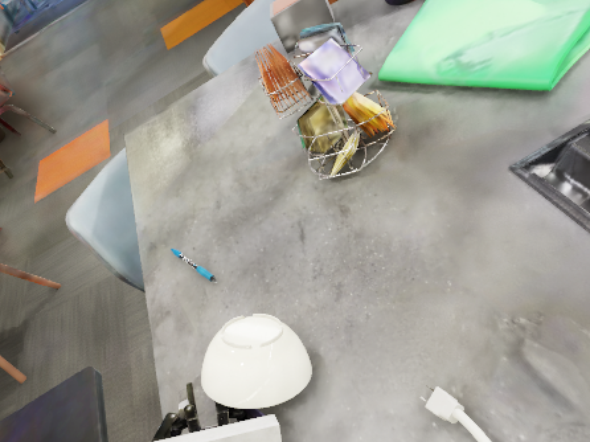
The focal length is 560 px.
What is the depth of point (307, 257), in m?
0.807
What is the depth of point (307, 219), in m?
0.862
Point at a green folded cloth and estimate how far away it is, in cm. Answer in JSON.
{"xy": [531, 44], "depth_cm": 84.5}
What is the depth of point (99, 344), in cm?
250.7
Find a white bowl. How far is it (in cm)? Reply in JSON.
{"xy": [248, 352], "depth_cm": 60.8}
